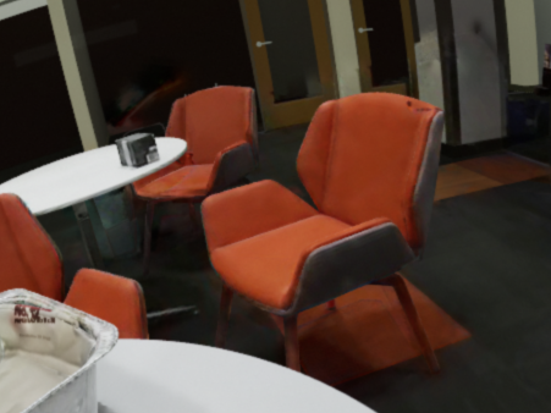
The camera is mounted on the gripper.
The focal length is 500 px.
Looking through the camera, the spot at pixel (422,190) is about 1.3m away.
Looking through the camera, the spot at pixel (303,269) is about 1.1m away.
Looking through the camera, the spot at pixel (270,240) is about 1.5m away.
